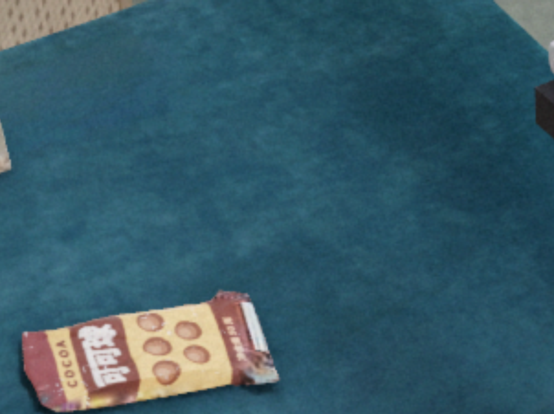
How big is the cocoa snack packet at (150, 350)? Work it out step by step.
Actual size ≈ 17.3 cm
Endpoints: (24, 369), (264, 334)
Size in pixels = √((264 - 24)² + (369 - 334)²) = 243 px
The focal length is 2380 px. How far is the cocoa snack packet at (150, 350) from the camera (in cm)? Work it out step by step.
Depth = focal length × actual size / size in pixels = 2380 × 17.3 / 243 = 169.4 cm
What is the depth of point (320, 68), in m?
1.993
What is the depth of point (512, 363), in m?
1.698
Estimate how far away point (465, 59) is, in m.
1.990
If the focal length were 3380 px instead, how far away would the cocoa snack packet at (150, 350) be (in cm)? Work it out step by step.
Depth = focal length × actual size / size in pixels = 3380 × 17.3 / 243 = 240.6 cm
